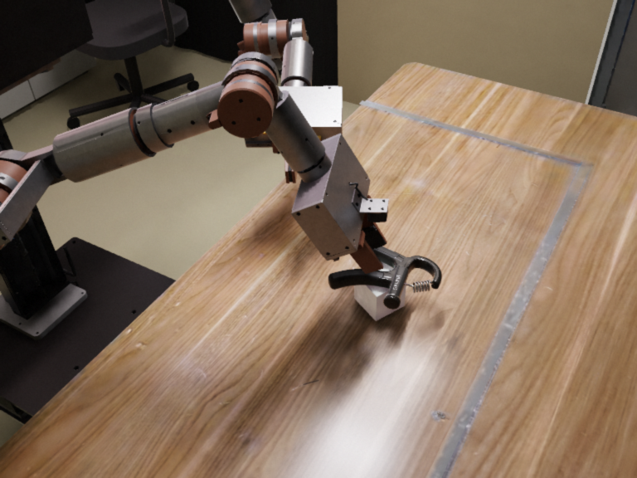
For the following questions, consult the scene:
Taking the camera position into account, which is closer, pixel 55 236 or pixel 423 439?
pixel 423 439

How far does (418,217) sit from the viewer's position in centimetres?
108.9

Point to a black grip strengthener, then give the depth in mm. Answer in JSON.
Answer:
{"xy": [402, 263], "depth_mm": 909}

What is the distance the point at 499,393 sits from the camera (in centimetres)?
82.9

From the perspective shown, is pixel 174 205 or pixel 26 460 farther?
pixel 174 205

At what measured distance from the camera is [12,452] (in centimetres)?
78.7

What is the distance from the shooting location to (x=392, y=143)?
125.4 cm

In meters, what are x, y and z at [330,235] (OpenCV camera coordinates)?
(0.014, -0.004, 0.768)

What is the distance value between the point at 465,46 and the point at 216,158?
111.8 centimetres

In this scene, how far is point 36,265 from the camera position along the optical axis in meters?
1.575

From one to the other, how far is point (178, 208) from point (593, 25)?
1.653 metres

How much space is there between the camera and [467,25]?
253.1 cm

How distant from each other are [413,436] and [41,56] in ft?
2.699

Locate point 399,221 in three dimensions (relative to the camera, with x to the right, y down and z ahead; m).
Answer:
(0.135, -0.030, 1.084)

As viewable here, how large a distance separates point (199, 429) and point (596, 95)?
223.0cm

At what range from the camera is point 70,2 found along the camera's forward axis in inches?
42.15

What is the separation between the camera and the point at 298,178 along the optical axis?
1179mm

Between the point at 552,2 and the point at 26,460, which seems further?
the point at 552,2
